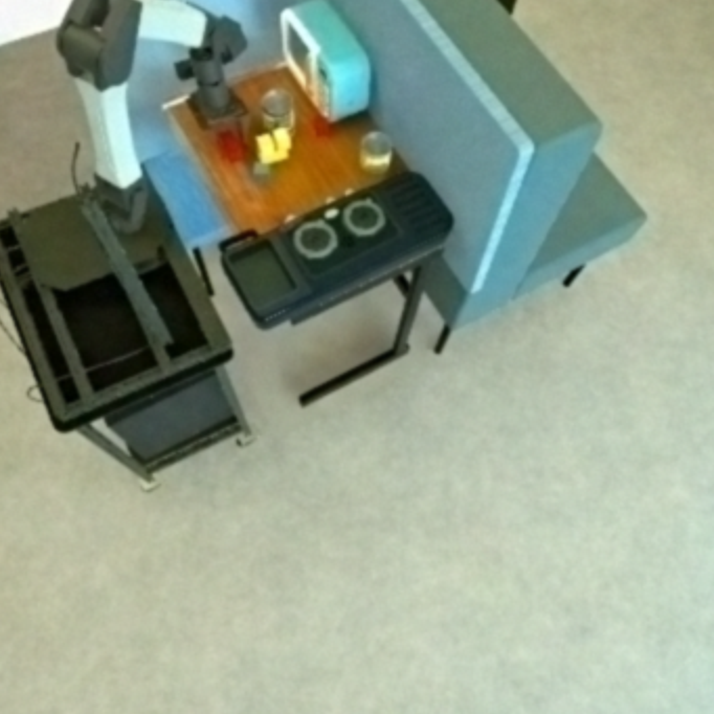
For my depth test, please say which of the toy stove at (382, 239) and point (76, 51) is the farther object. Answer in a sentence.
The toy stove at (382, 239) is deeper.
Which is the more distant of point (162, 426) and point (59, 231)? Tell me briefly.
Point (162, 426), I'd say.
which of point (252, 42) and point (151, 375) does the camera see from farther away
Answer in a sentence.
That would be point (252, 42).
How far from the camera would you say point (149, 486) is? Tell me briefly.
Somewhere near 1.65 m.
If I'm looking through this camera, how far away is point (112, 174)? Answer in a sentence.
I'd say 1.10 m.
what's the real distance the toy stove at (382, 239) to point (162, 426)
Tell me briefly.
Around 0.70 m.
